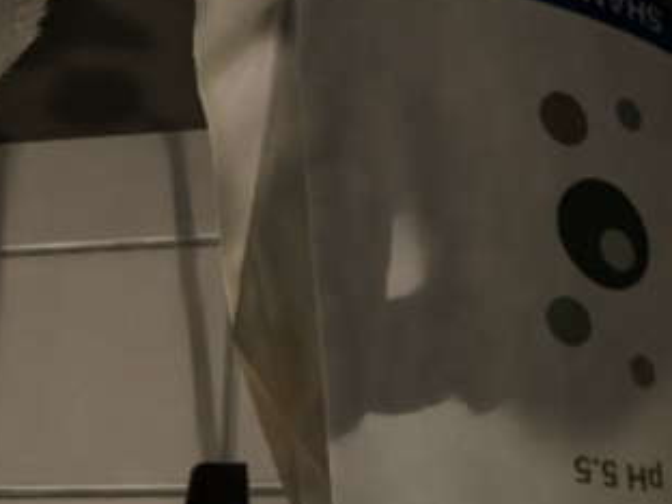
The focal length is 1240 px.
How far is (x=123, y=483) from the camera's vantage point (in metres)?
0.34

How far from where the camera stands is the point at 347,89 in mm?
179

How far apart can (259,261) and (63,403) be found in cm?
14.2

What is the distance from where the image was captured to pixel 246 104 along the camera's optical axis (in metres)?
0.24

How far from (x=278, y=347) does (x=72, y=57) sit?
5.30 inches

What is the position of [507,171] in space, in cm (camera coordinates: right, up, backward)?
(2.3, 1.1, -17.2)

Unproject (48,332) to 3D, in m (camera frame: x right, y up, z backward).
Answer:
(-0.084, -0.024, -0.359)

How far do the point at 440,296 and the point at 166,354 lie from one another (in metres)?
0.20

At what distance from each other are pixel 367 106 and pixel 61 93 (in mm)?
200

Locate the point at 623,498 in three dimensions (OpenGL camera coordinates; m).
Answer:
(0.038, -0.032, -0.164)

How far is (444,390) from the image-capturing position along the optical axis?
0.530ft

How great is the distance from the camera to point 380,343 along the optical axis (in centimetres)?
16.6

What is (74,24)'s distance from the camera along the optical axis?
1.060 ft

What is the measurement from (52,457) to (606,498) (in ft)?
0.71

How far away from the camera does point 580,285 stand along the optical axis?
0.17 metres

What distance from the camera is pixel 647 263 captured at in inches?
7.06

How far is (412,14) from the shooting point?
17.8 cm
